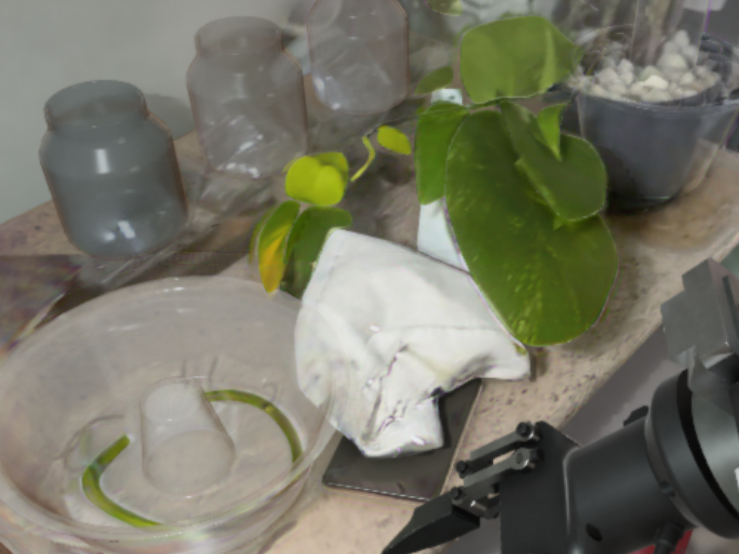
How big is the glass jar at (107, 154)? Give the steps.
Actual size ~ 14.7 cm
Endpoints: (83, 83), (141, 256)
Size in pixels = sqrt((141 - 83)**2 + (256 - 83)**2) = 182 px
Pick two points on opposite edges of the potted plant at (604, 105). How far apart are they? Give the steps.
Actual size ~ 24.1 cm
Endpoints: (512, 17), (692, 189)
Size in pixels = sqrt((692 - 512)**2 + (189 - 17)**2) = 249 px
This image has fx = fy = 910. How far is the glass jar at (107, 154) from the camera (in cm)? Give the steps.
Depth = focal length * actual size / size in pixels = 910 * 14.7 / 182 = 73.5 cm
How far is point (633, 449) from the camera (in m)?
0.361
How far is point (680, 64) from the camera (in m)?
0.800
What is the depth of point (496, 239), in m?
0.656
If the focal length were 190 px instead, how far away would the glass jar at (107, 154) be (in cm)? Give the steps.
Depth = focal length * actual size / size in pixels = 190 * 14.7 / 182 = 15.3 cm
